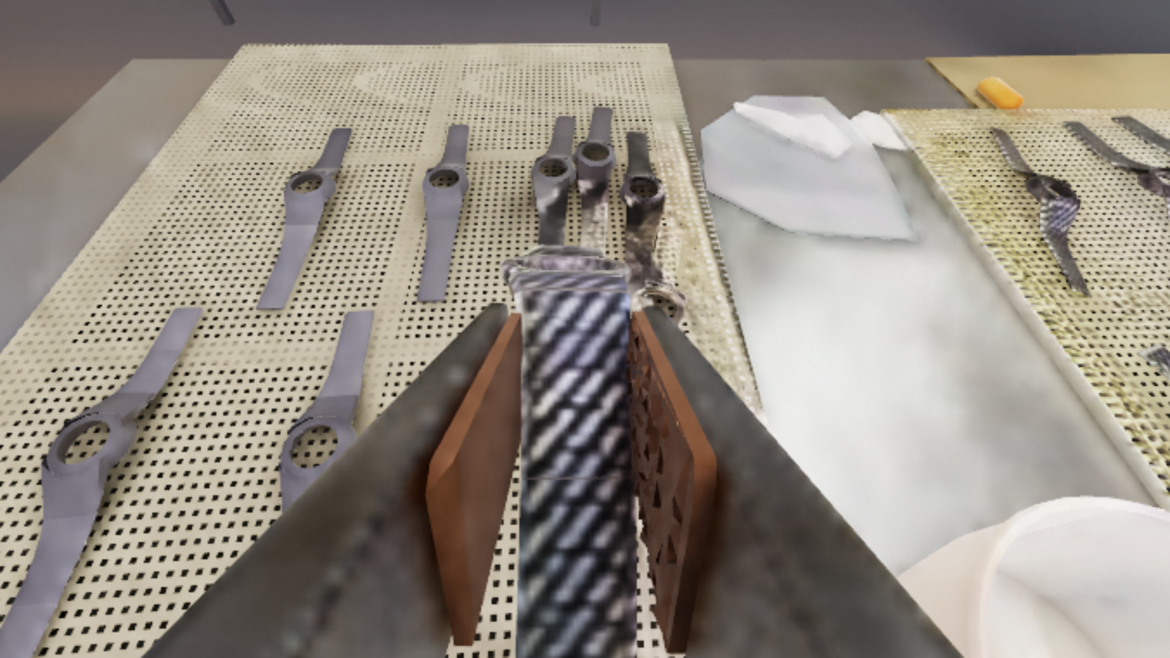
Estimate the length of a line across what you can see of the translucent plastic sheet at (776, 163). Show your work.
Physical size ≈ 16.8 cm
Opposite edges: (702, 159), (885, 170)
Size in pixels = √((885 − 702)² + (170 − 159)²) = 183 px
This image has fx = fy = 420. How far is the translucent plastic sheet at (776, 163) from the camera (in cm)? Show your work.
Depth = focal length × physical size ÷ size in pixels = 420 × 16.8 ÷ 183 = 38.6 cm
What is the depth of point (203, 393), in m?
0.256
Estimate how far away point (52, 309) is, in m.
0.288
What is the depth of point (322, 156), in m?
0.373
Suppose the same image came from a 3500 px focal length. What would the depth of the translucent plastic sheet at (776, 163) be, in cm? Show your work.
Depth = focal length × physical size ÷ size in pixels = 3500 × 16.8 ÷ 183 = 321.3 cm
